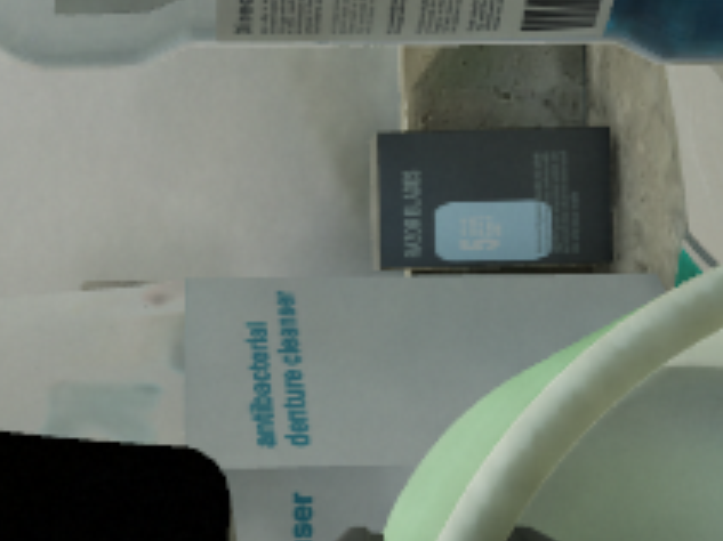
Tell me the distance between the camera and the small blade box at 478,210. (Unit: millimeters) Answer: 590
what's the real distance the small blade box at 478,210 to the spot at 310,231
(Unit: millimeters) Answer: 79
Which sits in front relative to the camera, the spot at 142,289 or the spot at 340,224? Answer: spot at 142,289
Which one is more distant from the lens: the spot at 77,94 or the spot at 522,426? Answer: spot at 77,94
Is distance camera to the spot at 382,409 smaller than 1000mm? (yes/no) Answer: Yes.
Say which is more distant from the camera: the spot at 310,231 or the spot at 635,320. Answer: spot at 310,231
Give the 3D distance separating the spot at 142,289 and the spot at 522,426. (Unit: millimeters) Answer: 424
